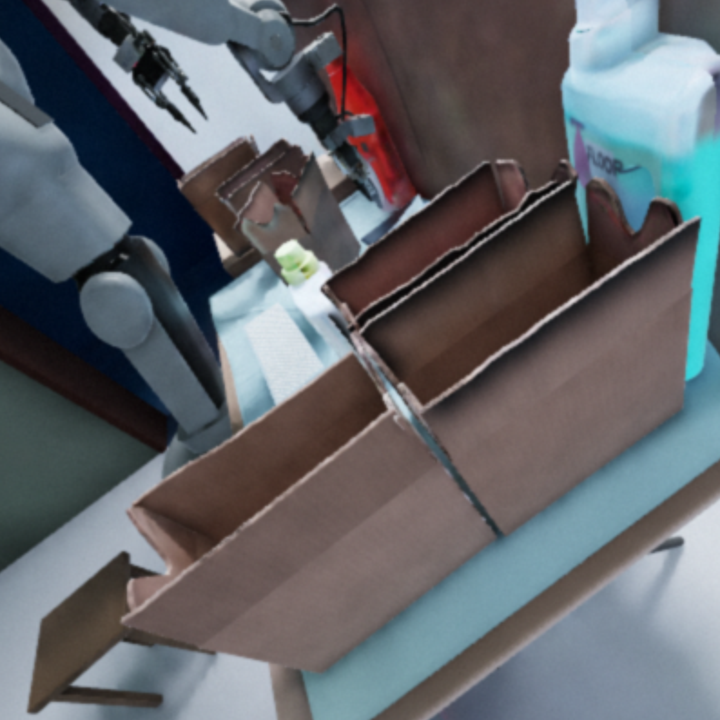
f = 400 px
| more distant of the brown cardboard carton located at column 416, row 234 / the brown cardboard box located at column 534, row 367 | the brown cardboard carton |
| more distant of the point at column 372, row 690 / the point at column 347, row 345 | the point at column 347, row 345 |
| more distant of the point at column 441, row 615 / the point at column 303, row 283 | the point at column 303, row 283 |
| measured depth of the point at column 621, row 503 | 0.290 metres |
